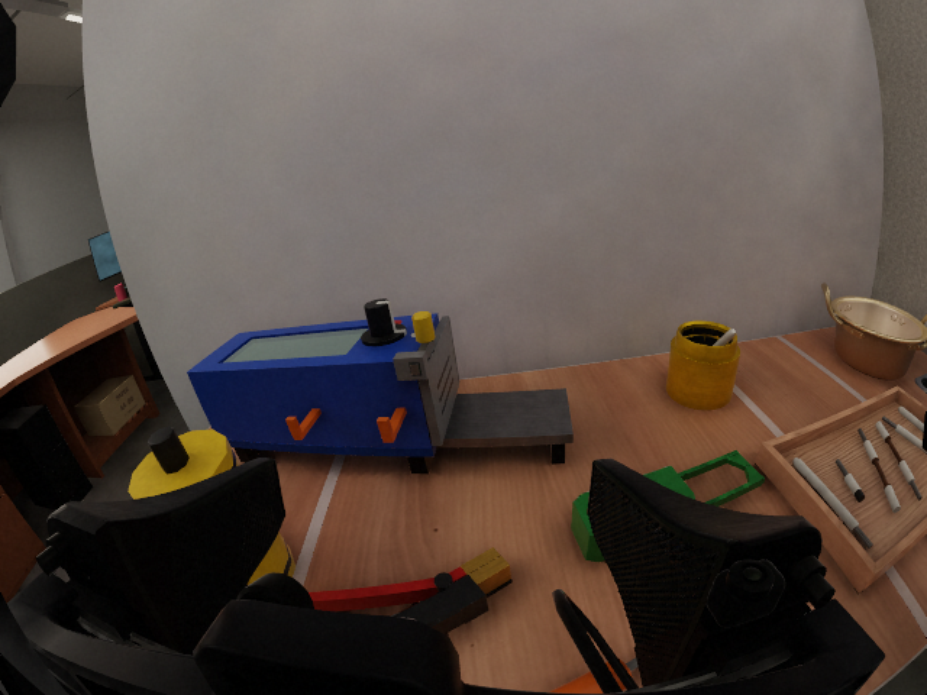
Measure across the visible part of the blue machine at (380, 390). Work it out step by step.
Real size ≈ 13.4 cm
Opposite edges: (377, 455), (386, 300)
Apparent size = √((386 - 377)² + (455 - 300)²) = 155 px
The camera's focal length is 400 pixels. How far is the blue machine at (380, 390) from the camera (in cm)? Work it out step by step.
Depth = focal length · real size / apparent size = 400 · 13.4 / 155 = 34.6 cm
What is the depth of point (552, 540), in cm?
26.5
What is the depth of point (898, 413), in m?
0.252
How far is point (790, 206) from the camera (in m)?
0.397
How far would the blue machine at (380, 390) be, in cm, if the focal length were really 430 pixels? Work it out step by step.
Depth = focal length · real size / apparent size = 430 · 13.4 / 155 = 37.2 cm
